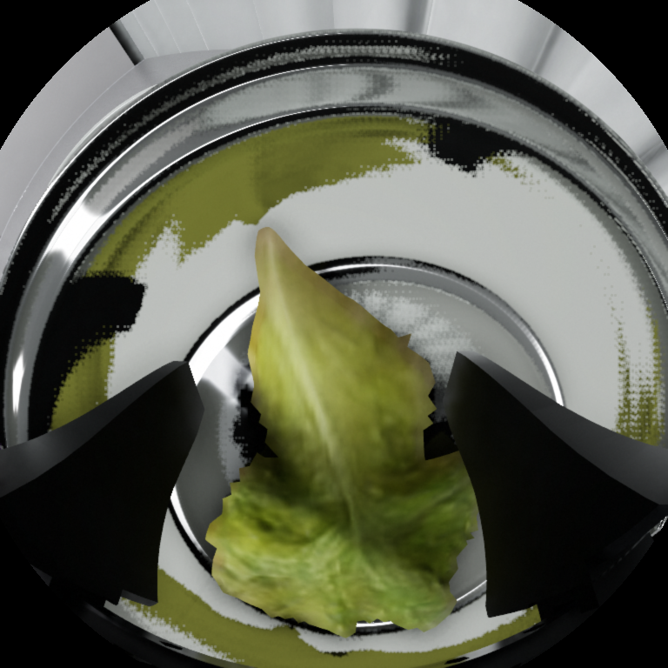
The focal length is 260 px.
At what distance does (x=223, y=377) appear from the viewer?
0.335 feet

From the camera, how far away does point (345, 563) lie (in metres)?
0.08

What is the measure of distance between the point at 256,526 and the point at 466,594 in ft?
0.40

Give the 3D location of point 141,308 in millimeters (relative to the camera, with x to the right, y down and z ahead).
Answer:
(-57, -8, 63)

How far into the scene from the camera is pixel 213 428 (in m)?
0.10

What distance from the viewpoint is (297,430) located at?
84 millimetres

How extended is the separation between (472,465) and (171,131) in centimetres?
11.0

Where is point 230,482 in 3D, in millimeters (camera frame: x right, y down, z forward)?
(-46, 65, 96)

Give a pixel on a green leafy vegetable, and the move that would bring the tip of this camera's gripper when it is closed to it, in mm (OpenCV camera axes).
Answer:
[329, 369], offset (3, -6, 0)

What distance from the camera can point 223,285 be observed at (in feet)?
0.28

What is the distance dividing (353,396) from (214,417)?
0.06 metres

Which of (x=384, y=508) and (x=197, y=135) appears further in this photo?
(x=384, y=508)

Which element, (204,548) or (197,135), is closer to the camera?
(197,135)

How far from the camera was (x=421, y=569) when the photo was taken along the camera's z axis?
0.07m

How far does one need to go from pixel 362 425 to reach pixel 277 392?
30 mm

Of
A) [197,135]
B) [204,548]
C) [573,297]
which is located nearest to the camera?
[197,135]

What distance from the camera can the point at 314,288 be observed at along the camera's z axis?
0.07 meters

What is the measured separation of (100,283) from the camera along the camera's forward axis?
45 millimetres
